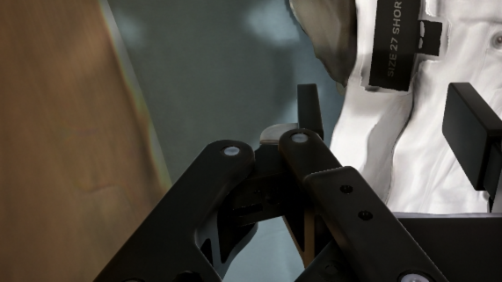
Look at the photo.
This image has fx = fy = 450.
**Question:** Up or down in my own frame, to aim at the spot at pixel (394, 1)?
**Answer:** up

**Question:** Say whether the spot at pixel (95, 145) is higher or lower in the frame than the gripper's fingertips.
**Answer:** lower

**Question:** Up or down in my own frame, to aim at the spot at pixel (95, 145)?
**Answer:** down

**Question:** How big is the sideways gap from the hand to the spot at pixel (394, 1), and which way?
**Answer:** right by 1.5 cm

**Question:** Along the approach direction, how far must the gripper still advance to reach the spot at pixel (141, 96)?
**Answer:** roughly 10.9 cm

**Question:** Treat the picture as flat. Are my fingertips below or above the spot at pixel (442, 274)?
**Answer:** above

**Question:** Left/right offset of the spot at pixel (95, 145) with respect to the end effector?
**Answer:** left by 12.8 cm

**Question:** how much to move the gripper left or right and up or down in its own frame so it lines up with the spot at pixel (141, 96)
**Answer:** left by 13.0 cm, down by 5.0 cm

